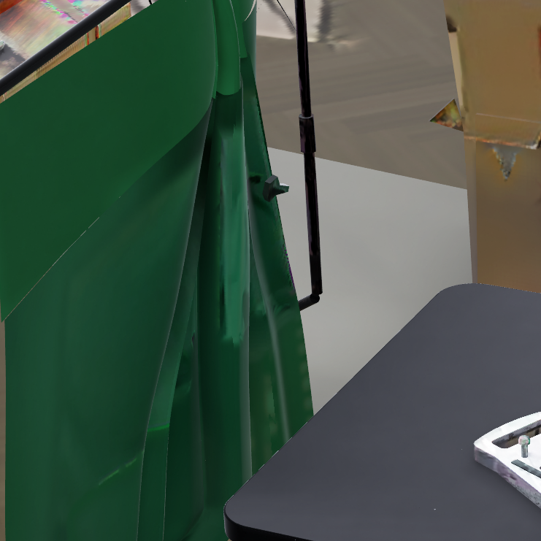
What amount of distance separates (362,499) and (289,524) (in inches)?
3.87

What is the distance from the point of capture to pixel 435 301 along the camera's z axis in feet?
12.322

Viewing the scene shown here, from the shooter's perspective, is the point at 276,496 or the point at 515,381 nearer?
the point at 276,496

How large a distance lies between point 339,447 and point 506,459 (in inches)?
8.29

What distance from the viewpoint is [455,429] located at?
3.436 metres

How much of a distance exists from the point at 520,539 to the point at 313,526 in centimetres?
23.6

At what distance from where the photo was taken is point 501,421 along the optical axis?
3448 millimetres

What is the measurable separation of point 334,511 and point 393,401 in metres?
0.274

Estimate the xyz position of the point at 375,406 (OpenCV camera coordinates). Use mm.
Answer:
(128, 166, 3501)

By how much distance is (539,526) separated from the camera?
3.218m

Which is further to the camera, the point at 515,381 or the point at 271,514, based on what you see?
the point at 515,381

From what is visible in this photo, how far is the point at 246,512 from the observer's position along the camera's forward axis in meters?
3.282

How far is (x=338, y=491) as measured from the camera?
331.5 cm

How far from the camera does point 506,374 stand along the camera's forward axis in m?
3.559

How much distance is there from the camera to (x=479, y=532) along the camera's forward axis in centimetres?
321.4

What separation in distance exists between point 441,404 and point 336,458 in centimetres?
18.0

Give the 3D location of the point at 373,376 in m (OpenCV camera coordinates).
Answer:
(0.128, 0.132, 3.573)

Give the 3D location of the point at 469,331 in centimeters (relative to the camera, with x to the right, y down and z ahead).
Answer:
(25.4, 7.8, 367.1)

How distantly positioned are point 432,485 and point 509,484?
0.292ft

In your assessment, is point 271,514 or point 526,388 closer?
point 271,514

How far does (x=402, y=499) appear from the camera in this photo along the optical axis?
329.1cm
